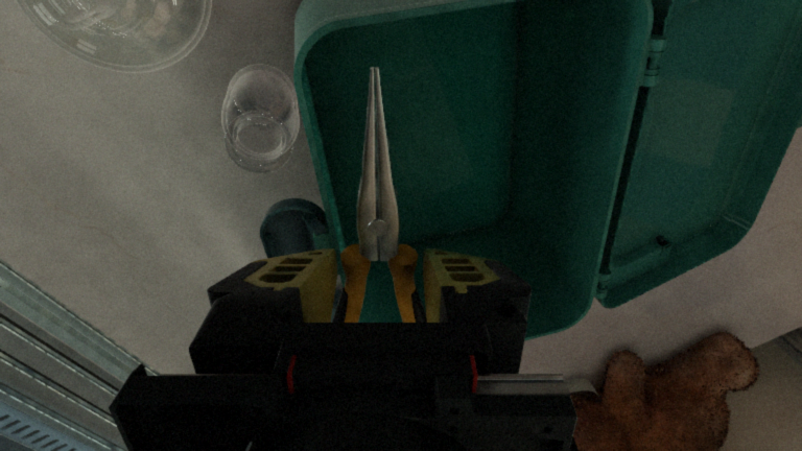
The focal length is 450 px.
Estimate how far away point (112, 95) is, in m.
0.277
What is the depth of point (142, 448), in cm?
10.2
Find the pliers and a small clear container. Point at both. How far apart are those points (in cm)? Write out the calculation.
Pliers: at (381, 212), depth: about 16.9 cm
Small clear container: at (257, 120), depth: about 22.7 cm
Difference in the image plane: about 8.1 cm
Depth difference = 22.7 - 16.9 = 5.8 cm
Total distance = sqrt(difference in the image plane^2 + depth difference^2) = sqrt(8.1^2 + 5.8^2) = 10.0 cm
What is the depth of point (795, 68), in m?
0.288
